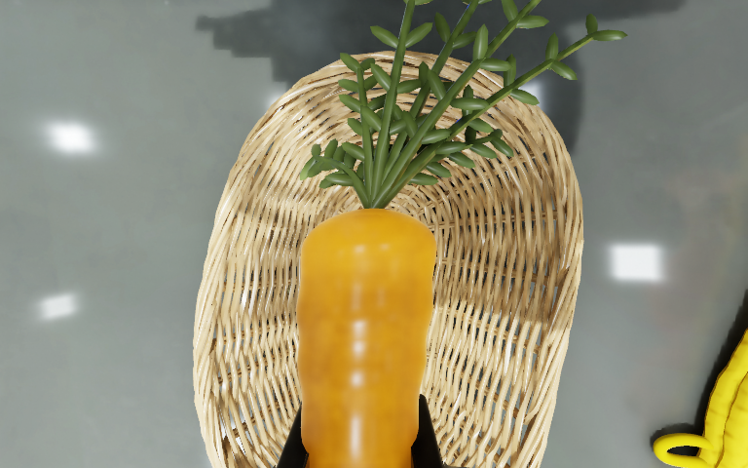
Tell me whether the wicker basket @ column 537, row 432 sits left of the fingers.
no
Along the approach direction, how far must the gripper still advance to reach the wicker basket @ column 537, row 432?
Close to 34 mm.
